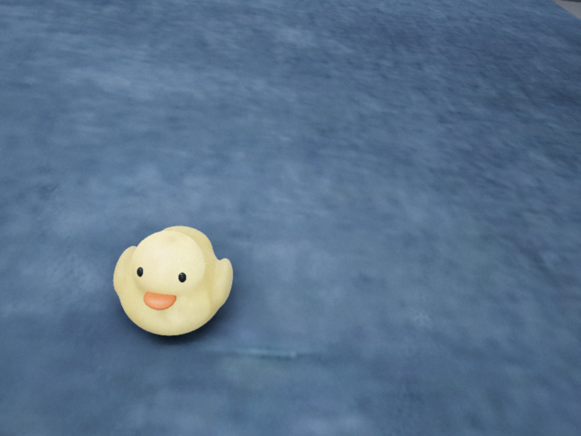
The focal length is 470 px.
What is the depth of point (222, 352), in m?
0.153
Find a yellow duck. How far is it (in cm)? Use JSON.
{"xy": [180, 269], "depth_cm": 13.5}
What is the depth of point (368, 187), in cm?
23.2
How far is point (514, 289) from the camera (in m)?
0.193
